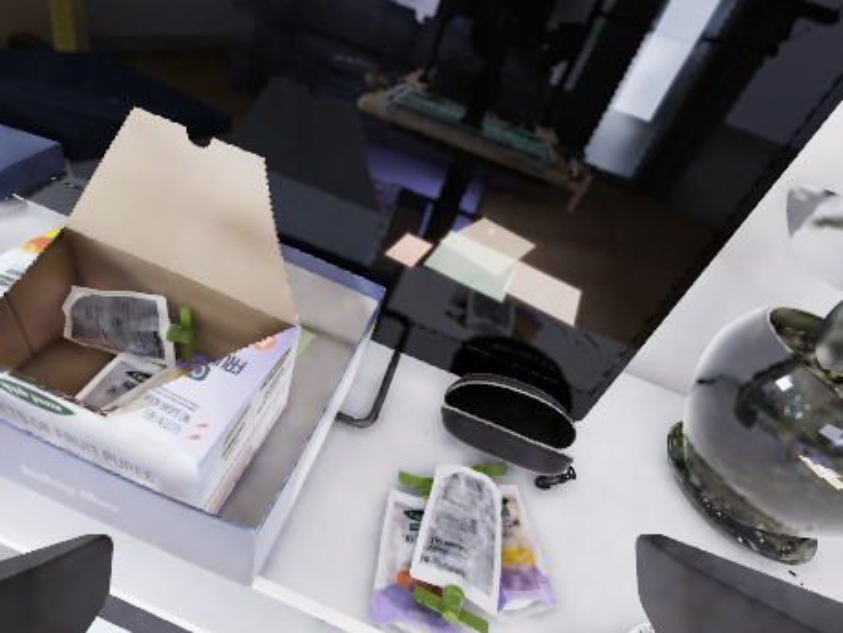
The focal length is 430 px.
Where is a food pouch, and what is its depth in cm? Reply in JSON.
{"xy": [469, 500], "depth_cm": 42.0}
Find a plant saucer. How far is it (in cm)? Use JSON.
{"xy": [763, 546], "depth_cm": 51.7}
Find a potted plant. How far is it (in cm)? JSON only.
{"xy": [794, 463], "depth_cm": 42.3}
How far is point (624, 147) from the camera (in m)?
0.383
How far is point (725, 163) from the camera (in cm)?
37.2
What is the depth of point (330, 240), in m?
0.499
